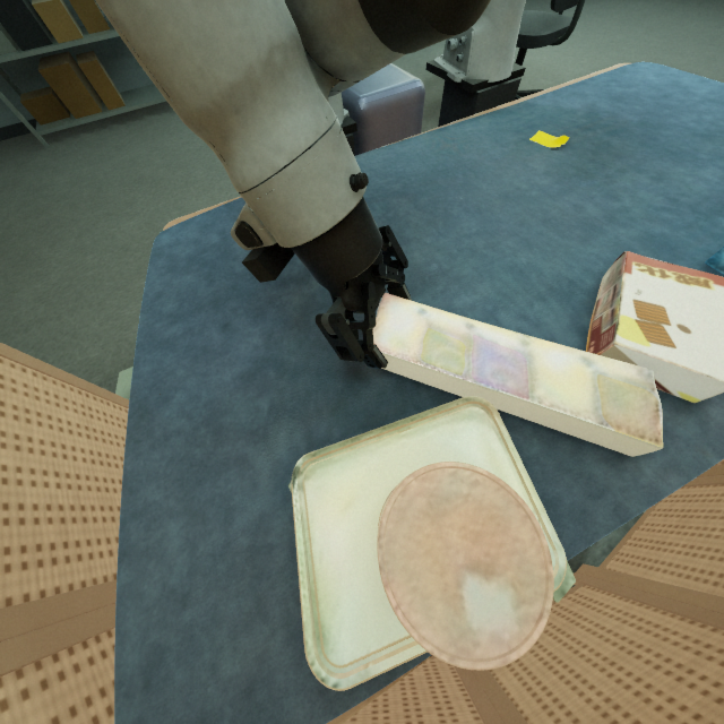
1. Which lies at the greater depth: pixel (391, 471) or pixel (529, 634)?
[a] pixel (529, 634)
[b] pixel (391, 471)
b
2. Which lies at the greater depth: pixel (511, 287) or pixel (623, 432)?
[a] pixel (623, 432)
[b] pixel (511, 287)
b
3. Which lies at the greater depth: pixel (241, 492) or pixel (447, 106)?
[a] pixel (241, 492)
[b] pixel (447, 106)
b
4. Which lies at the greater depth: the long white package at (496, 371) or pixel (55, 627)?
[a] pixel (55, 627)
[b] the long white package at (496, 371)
a
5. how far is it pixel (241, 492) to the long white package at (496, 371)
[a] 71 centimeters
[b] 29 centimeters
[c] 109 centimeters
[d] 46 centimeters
b
